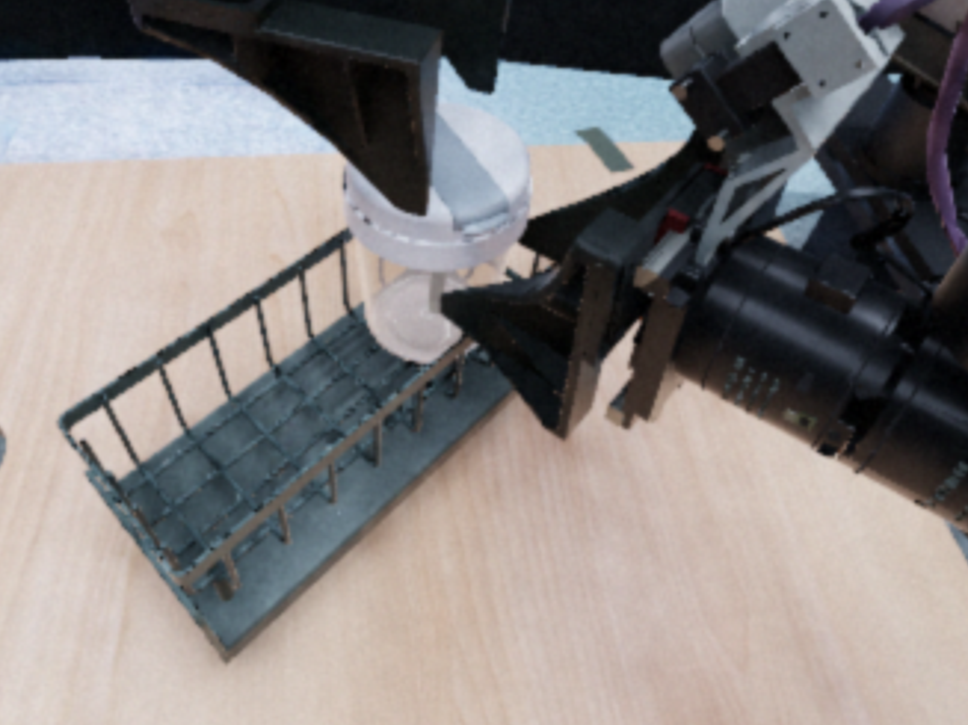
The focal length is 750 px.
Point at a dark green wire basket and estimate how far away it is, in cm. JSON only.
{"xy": [377, 427], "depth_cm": 32.1}
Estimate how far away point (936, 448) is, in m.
0.21
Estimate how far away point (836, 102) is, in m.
0.20
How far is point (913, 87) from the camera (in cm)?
48.0
